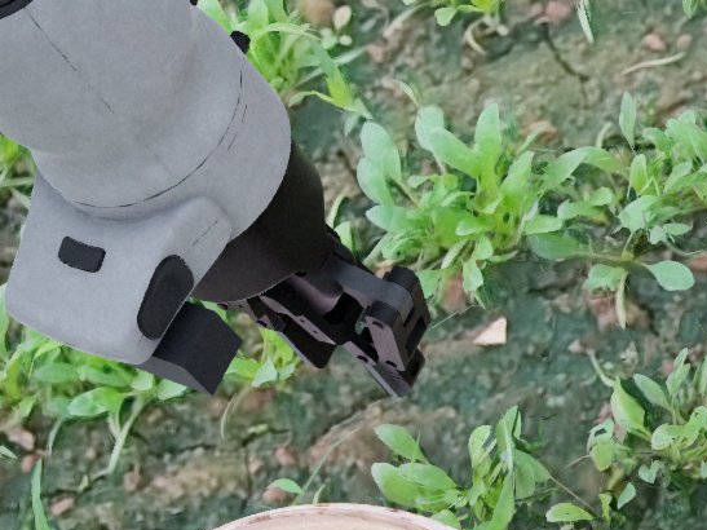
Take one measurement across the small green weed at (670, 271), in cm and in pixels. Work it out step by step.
True size: about 2.0 cm
Edge pixels: (661, 262), (687, 288)
Size in the image = sqrt((687 - 661)^2 + (288 - 262)^2) = 37 px
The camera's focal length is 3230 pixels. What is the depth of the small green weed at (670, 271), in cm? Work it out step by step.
Depth = focal length * true size / size in the image = 3230 * 2.0 / 37 = 174.6 cm
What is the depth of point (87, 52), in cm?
113.1
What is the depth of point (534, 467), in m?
1.752
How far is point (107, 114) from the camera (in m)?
1.155
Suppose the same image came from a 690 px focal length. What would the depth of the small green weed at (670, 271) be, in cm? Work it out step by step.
Depth = focal length * true size / size in the image = 690 * 2.0 / 37 = 37.3 cm
